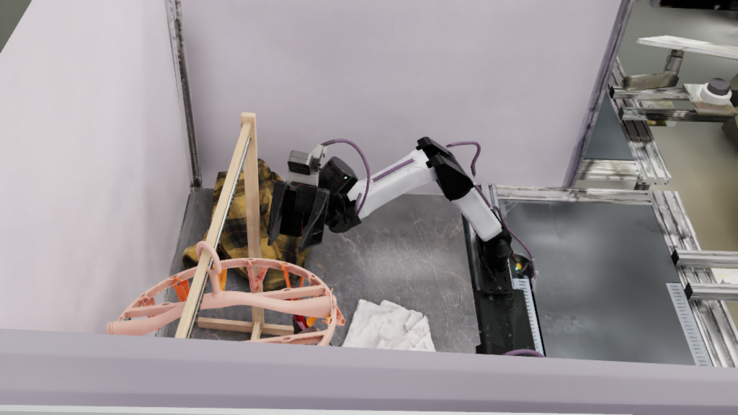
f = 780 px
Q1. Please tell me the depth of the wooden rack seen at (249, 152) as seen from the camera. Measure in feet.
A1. 4.6 ft from the camera.

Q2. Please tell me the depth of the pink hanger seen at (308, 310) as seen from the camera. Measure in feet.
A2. 3.8 ft from the camera.

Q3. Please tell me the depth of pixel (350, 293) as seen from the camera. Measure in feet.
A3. 6.1 ft from the camera.

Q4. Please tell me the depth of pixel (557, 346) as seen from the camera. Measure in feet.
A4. 5.8 ft from the camera.

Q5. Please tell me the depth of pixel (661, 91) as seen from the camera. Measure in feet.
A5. 8.1 ft from the camera.

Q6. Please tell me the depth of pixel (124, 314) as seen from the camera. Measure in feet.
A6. 3.9 ft from the camera.

